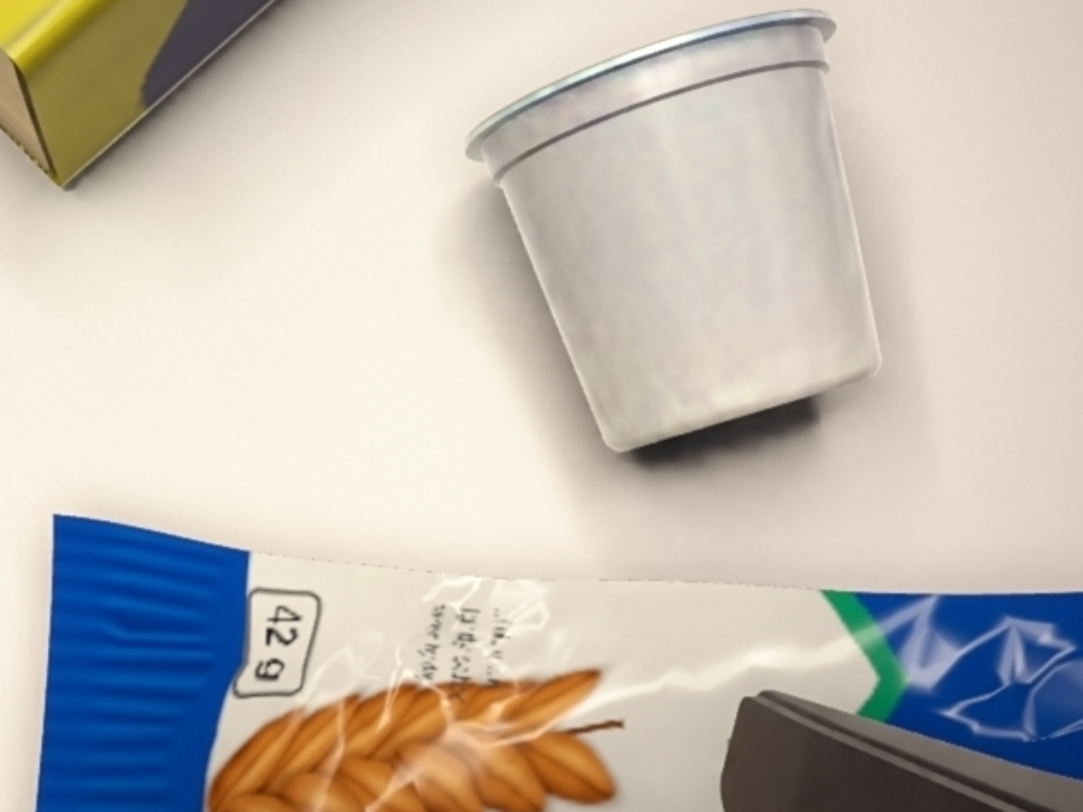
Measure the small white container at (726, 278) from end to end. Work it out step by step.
Real size ≈ 4.6 cm
Opposite edges: (638, 48), (747, 413)
Size in pixels = √((747 − 638)² + (413 − 48)²) = 381 px
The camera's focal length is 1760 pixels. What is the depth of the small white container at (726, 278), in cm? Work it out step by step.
Distance from the camera = focal length × real size ÷ size in pixels = 1760 × 4.6 ÷ 381 = 21.2 cm
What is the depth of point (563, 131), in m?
0.22
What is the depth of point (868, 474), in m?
0.25
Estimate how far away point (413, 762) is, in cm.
20.8
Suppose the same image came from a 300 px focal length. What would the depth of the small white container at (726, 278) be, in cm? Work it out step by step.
Distance from the camera = focal length × real size ÷ size in pixels = 300 × 4.6 ÷ 381 = 3.6 cm
